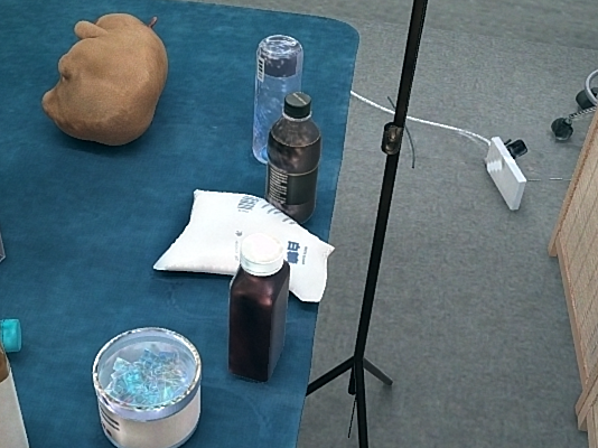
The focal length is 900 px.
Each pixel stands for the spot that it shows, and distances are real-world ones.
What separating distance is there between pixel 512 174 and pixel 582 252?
393 millimetres

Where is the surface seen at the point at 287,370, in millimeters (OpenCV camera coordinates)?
(-12, 151, 927)

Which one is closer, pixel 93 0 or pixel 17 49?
pixel 17 49

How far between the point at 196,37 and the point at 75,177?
37.5 cm

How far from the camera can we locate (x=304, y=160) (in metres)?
1.018

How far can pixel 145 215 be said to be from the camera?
42.92 inches

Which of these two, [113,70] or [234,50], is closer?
[113,70]

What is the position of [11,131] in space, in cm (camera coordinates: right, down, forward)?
(-37.9, -12.2, 119.6)

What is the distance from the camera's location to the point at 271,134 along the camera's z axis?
3.344ft

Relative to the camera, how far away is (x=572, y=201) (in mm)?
2066

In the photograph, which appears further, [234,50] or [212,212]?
[234,50]

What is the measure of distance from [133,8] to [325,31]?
310 mm

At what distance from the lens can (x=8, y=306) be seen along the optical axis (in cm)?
96.8

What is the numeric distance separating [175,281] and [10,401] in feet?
0.935

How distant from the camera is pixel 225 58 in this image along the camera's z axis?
136.5 centimetres

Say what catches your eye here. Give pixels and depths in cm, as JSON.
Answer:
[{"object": "light stand", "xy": [356, 360], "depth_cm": 149.4}, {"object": "brown plush toy", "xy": [132, 77], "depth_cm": 111.0}, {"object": "dark purple juice bottle", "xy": [267, 328], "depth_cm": 85.2}]

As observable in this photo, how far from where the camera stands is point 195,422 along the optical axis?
33.51 inches

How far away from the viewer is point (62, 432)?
2.800ft
